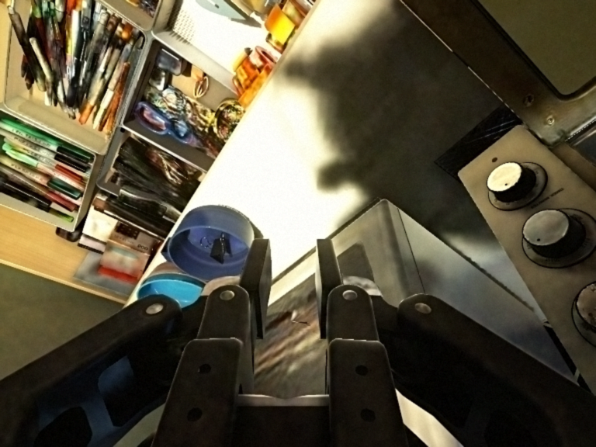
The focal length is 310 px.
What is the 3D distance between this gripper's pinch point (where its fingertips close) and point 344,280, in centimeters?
3.6

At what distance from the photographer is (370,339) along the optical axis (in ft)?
0.23

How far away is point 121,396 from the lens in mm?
83

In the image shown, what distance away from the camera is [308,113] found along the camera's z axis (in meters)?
0.32

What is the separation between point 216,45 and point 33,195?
45.9 cm

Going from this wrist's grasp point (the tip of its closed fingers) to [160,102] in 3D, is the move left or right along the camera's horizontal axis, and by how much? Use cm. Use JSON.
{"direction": "left", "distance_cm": 22.3}

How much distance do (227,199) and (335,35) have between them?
0.22 meters

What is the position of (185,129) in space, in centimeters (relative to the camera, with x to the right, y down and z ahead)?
(-19.5, -16.4, 53.7)

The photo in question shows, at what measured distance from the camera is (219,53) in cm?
46.3

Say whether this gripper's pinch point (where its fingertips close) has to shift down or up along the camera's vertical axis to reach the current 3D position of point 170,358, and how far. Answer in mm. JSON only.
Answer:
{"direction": "down", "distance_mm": 21}

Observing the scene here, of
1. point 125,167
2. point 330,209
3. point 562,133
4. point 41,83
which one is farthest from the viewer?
point 125,167

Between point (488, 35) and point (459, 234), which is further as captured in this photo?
point (459, 234)

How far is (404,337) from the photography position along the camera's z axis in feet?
0.26

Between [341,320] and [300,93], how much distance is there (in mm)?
273

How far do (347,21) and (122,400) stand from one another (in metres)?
0.30

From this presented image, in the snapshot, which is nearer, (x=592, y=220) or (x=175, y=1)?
(x=592, y=220)

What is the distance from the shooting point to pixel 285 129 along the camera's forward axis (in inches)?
13.00

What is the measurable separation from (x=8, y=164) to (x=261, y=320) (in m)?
0.68

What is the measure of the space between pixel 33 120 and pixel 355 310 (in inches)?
24.26

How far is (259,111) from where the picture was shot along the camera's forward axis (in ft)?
1.04

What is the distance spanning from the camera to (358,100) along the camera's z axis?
0.31 metres

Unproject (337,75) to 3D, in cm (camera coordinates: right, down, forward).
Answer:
(3.7, -14.0, 29.2)

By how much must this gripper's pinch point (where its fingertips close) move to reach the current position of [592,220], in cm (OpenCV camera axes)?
(19.6, -1.7, 6.9)

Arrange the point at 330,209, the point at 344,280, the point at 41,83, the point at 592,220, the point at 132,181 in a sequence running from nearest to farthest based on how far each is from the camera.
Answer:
the point at 344,280 < the point at 592,220 < the point at 330,209 < the point at 41,83 < the point at 132,181

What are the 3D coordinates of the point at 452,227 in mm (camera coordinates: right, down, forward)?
(211, 6, 423)

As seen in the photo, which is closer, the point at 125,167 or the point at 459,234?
the point at 459,234

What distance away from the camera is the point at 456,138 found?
0.33 meters
